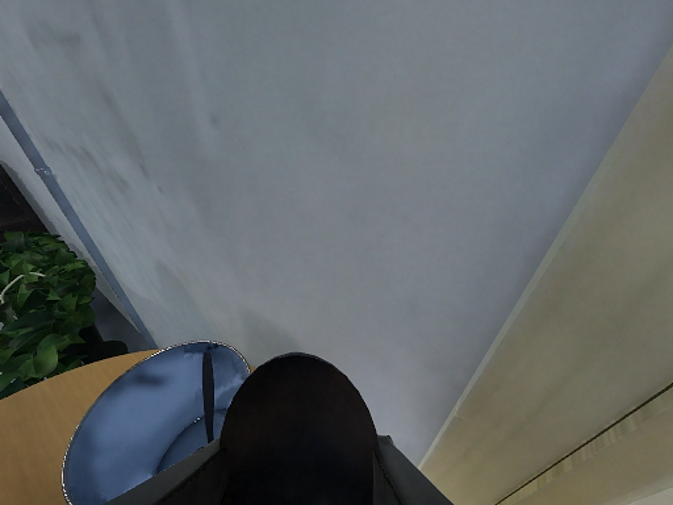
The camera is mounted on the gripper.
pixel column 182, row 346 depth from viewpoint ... 0.249 m
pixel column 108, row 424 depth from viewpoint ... 0.214 m
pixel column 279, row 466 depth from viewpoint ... 0.063 m
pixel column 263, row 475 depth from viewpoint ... 0.061 m
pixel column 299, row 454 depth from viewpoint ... 0.063 m
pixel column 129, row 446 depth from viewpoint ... 0.237 m
